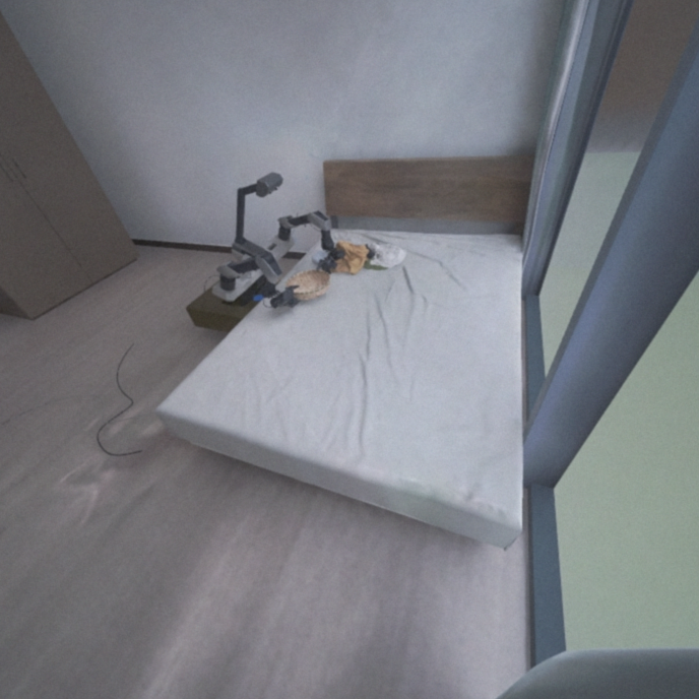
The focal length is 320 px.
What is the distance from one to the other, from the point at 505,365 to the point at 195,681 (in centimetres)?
158.4

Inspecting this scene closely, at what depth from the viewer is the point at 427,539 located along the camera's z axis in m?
1.309

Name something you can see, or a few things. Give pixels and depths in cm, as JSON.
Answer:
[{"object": "woven basket", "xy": [317, 292], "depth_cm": 188.3}, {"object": "white crumpled garment", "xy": [388, 260], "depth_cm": 212.2}]

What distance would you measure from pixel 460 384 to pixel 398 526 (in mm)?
643

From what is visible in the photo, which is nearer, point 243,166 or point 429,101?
point 429,101

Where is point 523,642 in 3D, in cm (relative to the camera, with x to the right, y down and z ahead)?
(56.6, 95.0, 106.3)

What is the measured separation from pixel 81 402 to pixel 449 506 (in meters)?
2.287

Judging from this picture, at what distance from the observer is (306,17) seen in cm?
199.5

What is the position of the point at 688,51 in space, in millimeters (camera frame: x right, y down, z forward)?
(550, -484, 506)

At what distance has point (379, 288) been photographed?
1.964 m

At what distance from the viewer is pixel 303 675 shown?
1070 millimetres

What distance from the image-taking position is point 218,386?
1.503m

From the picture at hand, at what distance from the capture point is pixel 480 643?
1.074m

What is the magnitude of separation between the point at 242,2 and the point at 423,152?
1500 millimetres

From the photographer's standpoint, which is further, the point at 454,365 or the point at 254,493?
the point at 254,493

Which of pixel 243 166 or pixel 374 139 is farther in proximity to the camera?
pixel 243 166

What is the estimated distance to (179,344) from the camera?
7.985ft

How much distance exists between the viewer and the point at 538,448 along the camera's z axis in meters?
1.209
